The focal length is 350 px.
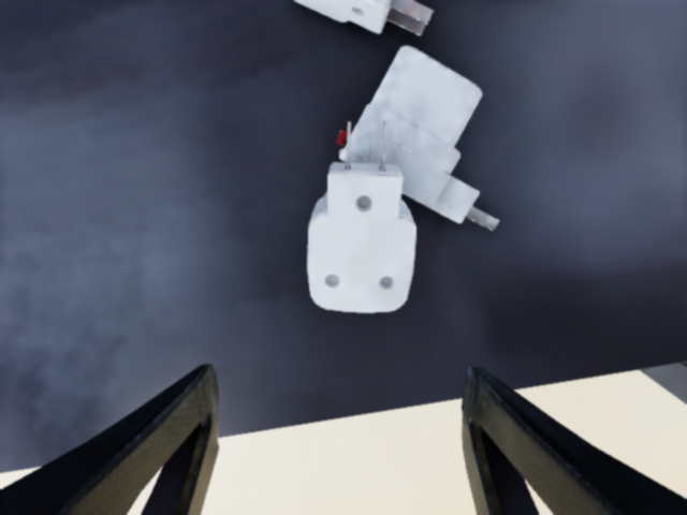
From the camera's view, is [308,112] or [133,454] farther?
[308,112]

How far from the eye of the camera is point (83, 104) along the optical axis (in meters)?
0.17

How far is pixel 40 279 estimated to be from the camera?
0.658ft

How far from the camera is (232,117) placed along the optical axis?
176mm

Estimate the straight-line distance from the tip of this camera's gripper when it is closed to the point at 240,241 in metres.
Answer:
0.12

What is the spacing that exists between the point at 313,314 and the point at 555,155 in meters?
0.15

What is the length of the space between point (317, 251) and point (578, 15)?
160mm

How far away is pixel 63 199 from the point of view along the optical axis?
0.19m

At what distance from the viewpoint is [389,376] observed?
0.21m

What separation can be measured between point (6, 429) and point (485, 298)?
31.1 centimetres

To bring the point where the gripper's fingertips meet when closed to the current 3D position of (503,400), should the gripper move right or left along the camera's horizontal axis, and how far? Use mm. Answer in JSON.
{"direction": "right", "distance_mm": 36}

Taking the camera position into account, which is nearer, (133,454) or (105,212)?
(133,454)

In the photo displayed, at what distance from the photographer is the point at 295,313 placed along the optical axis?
20.3cm

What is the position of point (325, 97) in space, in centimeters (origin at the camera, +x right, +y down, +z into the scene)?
(-0.9, -7.8, 17.2)

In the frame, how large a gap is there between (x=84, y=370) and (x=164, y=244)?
0.10 meters

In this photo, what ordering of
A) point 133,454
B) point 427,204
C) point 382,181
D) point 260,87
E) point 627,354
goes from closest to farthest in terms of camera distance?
point 133,454, point 382,181, point 427,204, point 260,87, point 627,354

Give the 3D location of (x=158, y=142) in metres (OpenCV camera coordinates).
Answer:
(-0.094, -0.058, 0.179)

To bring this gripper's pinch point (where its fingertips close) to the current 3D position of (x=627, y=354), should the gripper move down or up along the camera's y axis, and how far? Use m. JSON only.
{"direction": "down", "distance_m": 0.022}

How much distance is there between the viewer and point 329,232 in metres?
0.13

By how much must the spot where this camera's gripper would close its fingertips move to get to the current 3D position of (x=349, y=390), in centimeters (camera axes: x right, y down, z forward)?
(0.5, 4.6, 12.1)

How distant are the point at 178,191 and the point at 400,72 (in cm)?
12.5

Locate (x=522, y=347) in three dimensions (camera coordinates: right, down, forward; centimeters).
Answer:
(10.4, 5.2, 20.6)

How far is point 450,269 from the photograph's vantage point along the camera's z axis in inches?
7.64

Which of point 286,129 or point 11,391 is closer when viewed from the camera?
point 286,129

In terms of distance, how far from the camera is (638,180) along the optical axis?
0.18 metres

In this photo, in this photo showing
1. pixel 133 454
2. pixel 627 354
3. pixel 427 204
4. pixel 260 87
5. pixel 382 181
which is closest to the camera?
pixel 133 454

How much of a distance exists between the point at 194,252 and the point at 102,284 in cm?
5.8
